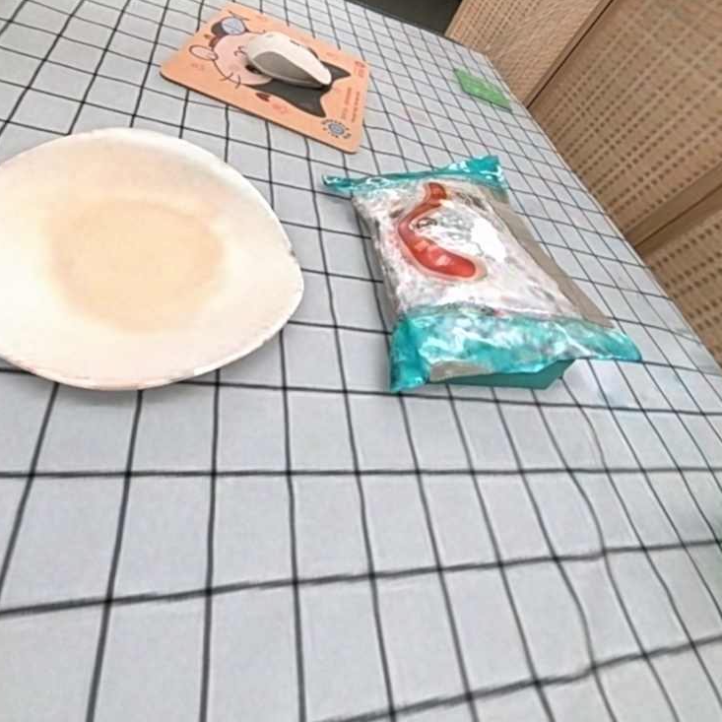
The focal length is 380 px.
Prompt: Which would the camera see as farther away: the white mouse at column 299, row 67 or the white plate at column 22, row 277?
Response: white mouse

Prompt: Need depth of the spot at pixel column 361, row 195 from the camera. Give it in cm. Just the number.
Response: 31.8

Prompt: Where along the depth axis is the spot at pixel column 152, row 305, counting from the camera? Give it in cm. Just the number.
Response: 20.2

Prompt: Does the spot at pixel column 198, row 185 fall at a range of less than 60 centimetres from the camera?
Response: Yes

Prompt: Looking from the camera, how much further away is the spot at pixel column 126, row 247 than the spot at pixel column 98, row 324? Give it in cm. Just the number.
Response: 2.8

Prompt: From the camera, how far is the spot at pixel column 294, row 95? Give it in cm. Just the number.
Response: 38.9

